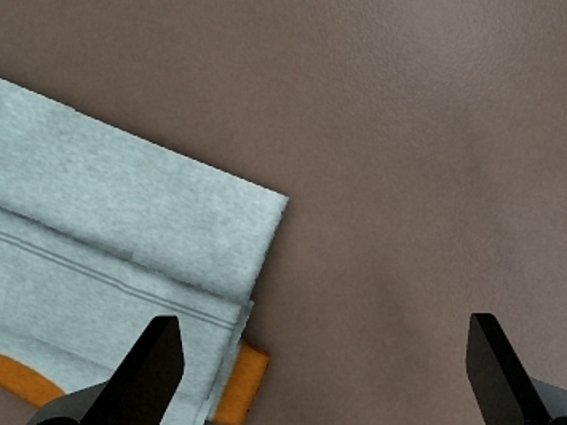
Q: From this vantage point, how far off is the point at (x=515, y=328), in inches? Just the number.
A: 10.5
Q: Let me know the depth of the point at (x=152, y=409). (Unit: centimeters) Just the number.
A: 11.6
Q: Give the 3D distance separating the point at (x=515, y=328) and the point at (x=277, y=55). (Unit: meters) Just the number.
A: 0.238
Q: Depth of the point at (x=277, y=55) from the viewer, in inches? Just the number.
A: 9.3
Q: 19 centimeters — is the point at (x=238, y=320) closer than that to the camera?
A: No
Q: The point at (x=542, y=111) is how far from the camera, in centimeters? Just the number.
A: 22.0
